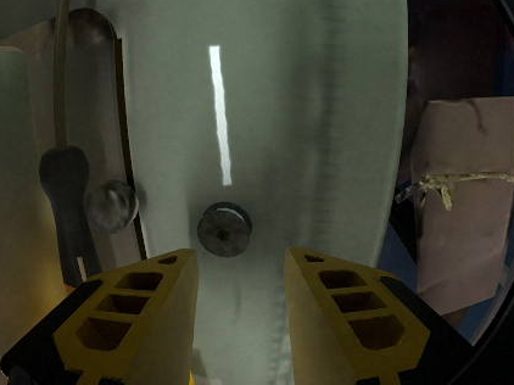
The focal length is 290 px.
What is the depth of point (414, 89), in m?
0.463
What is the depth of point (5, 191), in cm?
9.6
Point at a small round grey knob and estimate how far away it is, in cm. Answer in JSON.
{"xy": [122, 204], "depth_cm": 11.1}
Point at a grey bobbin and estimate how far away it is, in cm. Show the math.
Location: (217, 216)
Edges: (213, 254), (237, 205)
Size in the image = √((237 - 213)² + (254 - 205)²) = 55 px
True size ≈ 2.3 cm
Depth = focal length × true size / size in the image = 290 × 2.3 / 55 = 12.1 cm
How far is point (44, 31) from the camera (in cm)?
9.8
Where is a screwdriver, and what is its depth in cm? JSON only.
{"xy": [73, 176], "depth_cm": 10.2}
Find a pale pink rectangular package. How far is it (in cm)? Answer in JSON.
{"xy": [464, 179], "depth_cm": 32.3}
